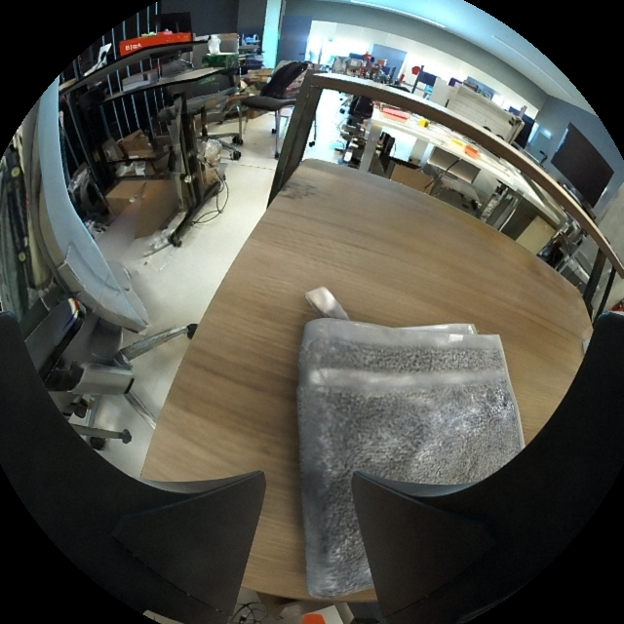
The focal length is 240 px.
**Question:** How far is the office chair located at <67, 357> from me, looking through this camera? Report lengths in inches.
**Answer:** 12 in

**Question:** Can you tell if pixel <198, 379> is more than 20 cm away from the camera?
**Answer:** no

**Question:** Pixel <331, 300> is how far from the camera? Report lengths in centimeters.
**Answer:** 15 cm

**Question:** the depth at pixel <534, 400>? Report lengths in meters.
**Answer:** 0.16 m

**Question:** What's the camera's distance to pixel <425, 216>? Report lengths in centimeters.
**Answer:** 26 cm

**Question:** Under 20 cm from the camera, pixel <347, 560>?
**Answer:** yes

